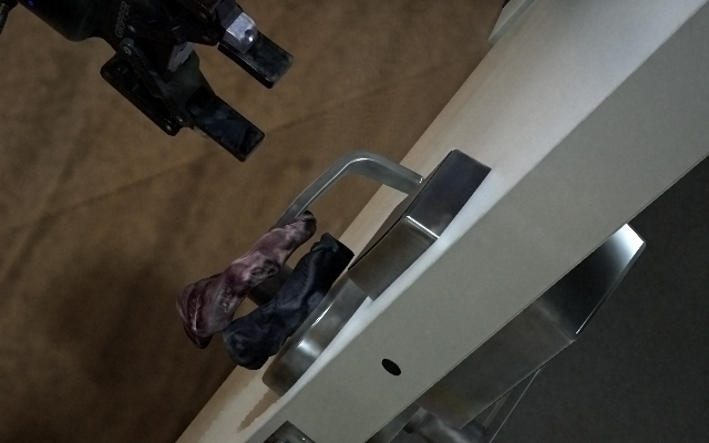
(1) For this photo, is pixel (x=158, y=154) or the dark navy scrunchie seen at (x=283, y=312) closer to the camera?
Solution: Depth-wise, of pixel (x=158, y=154) and the dark navy scrunchie seen at (x=283, y=312), the nearer is the dark navy scrunchie seen at (x=283, y=312).
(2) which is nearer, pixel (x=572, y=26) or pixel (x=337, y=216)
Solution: Between pixel (x=572, y=26) and pixel (x=337, y=216), the one more in the foreground is pixel (x=572, y=26).
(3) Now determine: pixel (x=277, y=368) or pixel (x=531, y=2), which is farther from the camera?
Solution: Between pixel (x=277, y=368) and pixel (x=531, y=2), the object deeper in the scene is pixel (x=531, y=2).
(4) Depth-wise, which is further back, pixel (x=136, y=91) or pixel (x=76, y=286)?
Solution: Of pixel (x=136, y=91) and pixel (x=76, y=286), the one with the larger depth is pixel (x=76, y=286).
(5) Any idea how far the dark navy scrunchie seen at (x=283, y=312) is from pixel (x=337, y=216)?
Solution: The vector from the dark navy scrunchie seen at (x=283, y=312) to pixel (x=337, y=216) has a length of 1.15 meters.
